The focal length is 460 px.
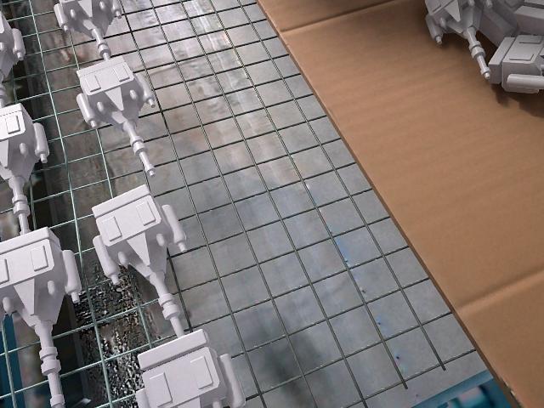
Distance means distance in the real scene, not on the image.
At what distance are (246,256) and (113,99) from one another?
4.04 inches

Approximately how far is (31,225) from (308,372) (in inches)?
5.52

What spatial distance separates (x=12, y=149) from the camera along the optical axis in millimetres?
204

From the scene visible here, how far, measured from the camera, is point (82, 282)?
240 mm

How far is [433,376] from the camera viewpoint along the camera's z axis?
0.218 metres

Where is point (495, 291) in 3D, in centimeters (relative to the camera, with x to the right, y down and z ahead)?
(8.7, 3.4, 18.1)

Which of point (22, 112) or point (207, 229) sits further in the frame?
point (207, 229)

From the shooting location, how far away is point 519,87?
0.741 feet

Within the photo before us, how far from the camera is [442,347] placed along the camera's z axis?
22.5 cm

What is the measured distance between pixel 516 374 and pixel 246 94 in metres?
0.219

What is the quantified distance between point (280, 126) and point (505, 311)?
168 millimetres

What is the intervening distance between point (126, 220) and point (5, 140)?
2.79 inches

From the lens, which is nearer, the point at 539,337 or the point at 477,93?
the point at 539,337

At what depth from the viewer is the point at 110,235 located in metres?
0.179

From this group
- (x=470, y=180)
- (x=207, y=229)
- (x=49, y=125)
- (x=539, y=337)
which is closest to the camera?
(x=539, y=337)

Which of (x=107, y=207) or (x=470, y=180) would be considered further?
(x=470, y=180)

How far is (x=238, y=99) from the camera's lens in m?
0.303

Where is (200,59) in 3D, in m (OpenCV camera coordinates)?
(-0.050, -0.100, 0.321)

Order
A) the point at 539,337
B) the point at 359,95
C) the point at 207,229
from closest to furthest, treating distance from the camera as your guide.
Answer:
1. the point at 539,337
2. the point at 359,95
3. the point at 207,229

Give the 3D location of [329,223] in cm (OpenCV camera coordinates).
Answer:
(3.2, 1.1, 25.8)

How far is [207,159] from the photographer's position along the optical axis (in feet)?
0.915

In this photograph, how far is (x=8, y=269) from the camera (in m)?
0.172

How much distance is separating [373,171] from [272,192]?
0.073 metres
